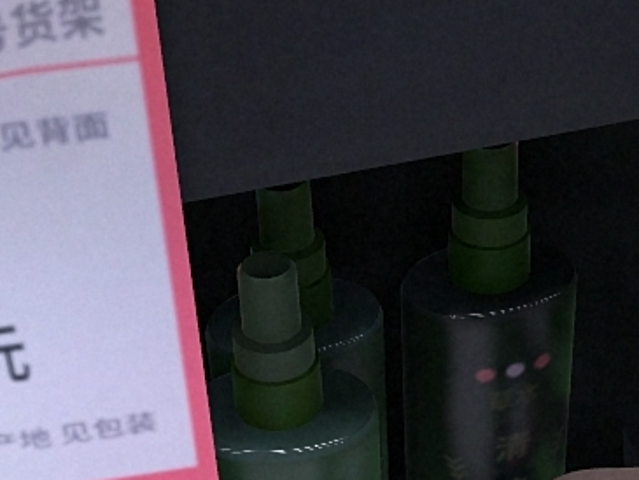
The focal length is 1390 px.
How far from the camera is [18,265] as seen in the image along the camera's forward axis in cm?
24.4

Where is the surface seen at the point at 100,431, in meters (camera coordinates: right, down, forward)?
(-0.042, 0.037, 0.266)

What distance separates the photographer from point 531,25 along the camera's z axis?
25.1 cm

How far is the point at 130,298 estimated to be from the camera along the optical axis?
25.4 cm

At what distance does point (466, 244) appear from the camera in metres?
0.392

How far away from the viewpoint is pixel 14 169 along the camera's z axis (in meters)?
0.234

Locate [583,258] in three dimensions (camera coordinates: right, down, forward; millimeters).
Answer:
(87, 6, 477)

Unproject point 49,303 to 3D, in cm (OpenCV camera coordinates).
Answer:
(-4.9, 1.2, 24.9)

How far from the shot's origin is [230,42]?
0.238m

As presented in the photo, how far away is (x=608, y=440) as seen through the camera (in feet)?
1.724

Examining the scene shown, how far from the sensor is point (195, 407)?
270 millimetres

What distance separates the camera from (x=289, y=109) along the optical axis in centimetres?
24.8
